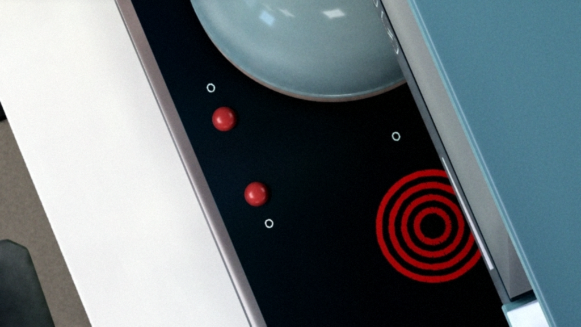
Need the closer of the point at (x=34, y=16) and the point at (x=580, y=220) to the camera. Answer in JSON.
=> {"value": "point at (x=580, y=220)"}
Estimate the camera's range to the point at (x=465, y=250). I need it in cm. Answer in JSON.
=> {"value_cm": 84.0}
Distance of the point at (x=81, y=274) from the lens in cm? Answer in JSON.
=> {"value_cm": 84.7}
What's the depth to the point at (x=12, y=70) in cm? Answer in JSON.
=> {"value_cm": 85.8}
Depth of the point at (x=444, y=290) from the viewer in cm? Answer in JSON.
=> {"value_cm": 83.8}
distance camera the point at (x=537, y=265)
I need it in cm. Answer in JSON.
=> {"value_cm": 45.1}
